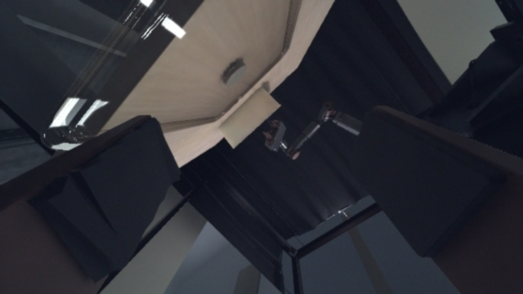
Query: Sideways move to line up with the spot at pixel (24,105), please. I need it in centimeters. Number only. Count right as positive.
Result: -23
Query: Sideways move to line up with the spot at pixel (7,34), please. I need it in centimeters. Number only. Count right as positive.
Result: -23
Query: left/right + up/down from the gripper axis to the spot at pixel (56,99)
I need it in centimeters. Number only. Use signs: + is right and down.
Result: (-19, 1)
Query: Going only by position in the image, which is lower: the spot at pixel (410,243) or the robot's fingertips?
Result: the spot at pixel (410,243)
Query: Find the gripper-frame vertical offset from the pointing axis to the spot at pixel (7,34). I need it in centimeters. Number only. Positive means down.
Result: -4
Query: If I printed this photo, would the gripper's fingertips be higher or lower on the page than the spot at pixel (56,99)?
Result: lower
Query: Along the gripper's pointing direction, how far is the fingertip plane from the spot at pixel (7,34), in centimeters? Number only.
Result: 14
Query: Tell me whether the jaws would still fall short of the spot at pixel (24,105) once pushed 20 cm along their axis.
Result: nope
